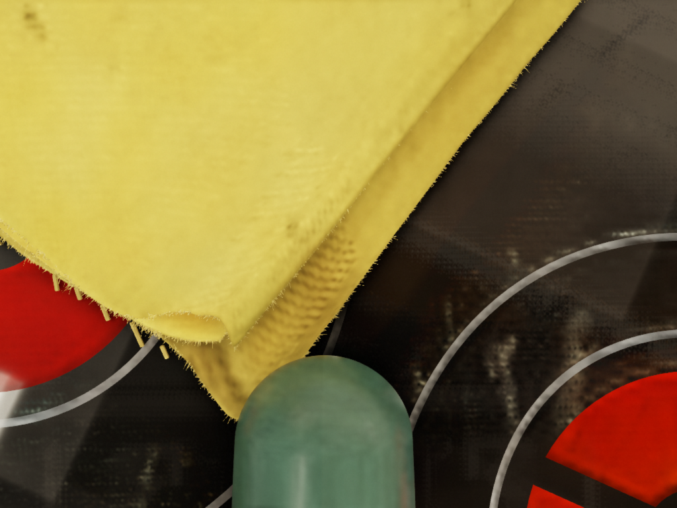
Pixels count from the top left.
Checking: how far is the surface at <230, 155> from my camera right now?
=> The surface at <230, 155> sits about 9.7 cm away.
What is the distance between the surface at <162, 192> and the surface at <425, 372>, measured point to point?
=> About 4.6 cm apart.
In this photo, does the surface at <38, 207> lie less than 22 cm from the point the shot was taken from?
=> Yes.
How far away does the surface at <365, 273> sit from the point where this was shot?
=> Around 10.1 cm.
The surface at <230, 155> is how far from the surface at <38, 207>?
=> They're about 2.7 cm apart.
